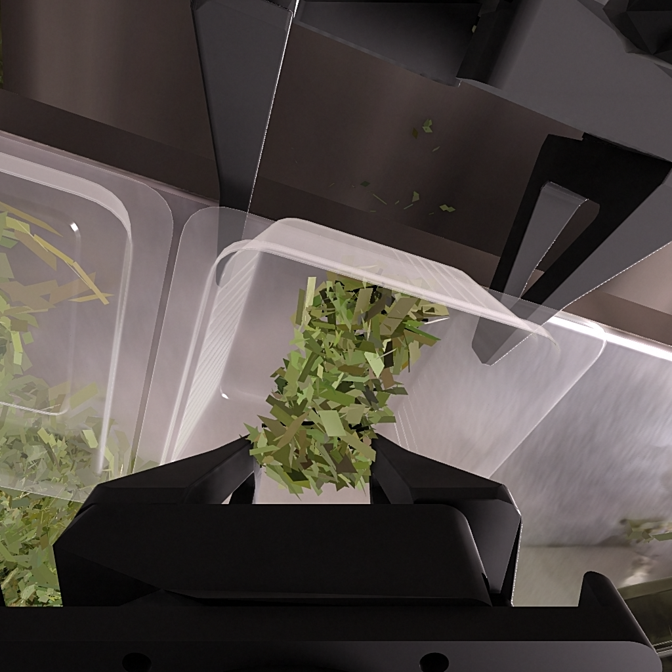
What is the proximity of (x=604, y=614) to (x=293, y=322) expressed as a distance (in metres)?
0.128

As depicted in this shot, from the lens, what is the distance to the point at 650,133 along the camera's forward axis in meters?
0.128

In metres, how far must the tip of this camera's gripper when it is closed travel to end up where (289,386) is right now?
0.032

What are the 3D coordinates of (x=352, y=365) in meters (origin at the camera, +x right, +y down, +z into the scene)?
(0.006, 0.010, 0.191)

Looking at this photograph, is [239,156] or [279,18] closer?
[279,18]

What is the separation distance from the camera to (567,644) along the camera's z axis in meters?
0.074

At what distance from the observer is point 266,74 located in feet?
0.386

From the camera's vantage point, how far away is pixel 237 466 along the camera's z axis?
143 millimetres

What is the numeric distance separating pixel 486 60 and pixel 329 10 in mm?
56

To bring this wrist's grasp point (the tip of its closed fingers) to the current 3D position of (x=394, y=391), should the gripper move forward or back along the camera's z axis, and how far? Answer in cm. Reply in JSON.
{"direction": "forward", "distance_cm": 2.7}

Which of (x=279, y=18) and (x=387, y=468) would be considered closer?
(x=279, y=18)

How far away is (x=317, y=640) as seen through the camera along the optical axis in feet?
0.241

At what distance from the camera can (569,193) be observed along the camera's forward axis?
18.4cm

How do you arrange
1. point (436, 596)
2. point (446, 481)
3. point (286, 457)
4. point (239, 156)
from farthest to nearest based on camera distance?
1. point (286, 457)
2. point (239, 156)
3. point (446, 481)
4. point (436, 596)

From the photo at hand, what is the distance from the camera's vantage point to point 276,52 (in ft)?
0.375

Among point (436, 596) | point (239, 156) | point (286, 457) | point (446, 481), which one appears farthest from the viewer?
point (286, 457)

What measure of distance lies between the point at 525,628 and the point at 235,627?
0.039 meters

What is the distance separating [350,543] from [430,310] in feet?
0.333

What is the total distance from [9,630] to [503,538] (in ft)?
0.263

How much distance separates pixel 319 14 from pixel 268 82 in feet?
0.159

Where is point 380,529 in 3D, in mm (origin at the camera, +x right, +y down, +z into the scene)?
(8, 33, 94)

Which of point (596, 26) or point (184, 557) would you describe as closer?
point (184, 557)

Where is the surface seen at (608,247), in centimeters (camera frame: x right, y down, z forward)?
(7.2, -2.3, 14.6)

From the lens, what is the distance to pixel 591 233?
150mm

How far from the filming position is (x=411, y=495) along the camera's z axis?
102mm

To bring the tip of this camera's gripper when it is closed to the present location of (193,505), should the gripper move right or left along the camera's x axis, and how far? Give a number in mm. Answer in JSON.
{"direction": "left", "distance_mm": 18}

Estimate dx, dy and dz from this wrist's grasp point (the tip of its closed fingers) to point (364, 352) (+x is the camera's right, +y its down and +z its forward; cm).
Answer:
(1.6, -3.2, 0.5)
